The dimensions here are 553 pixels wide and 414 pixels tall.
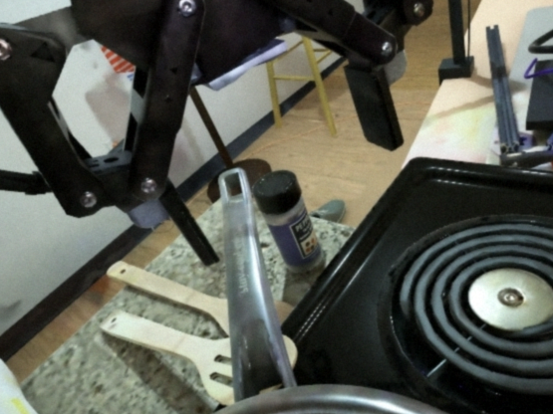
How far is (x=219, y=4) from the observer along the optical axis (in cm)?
13.8

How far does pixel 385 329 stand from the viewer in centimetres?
31.6

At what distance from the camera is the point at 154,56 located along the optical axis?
13.2cm

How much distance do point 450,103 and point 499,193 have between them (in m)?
0.522

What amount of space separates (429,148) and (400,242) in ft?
1.427

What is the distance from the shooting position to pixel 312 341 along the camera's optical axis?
1.101ft

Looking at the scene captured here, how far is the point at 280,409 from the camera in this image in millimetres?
159

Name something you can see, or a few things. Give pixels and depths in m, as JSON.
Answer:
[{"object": "black capped shaker", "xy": [295, 221], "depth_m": 0.426}, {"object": "dark grey saucepan", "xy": [250, 339], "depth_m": 0.214}, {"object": "slotted wooden spoon", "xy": [178, 346], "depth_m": 0.387}]

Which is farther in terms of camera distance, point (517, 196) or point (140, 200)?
point (517, 196)

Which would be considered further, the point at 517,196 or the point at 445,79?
the point at 445,79

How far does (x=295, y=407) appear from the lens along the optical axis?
6.23 inches

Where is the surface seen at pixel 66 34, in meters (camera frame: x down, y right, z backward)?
(-0.050, -0.061, -0.130)

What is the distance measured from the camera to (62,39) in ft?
0.428

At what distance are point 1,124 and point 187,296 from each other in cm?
158.9

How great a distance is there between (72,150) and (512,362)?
262 mm

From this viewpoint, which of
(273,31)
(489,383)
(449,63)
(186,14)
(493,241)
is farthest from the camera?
(449,63)

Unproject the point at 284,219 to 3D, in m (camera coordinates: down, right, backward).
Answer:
(0.012, 0.008, -0.420)

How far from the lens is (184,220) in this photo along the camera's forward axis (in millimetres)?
162
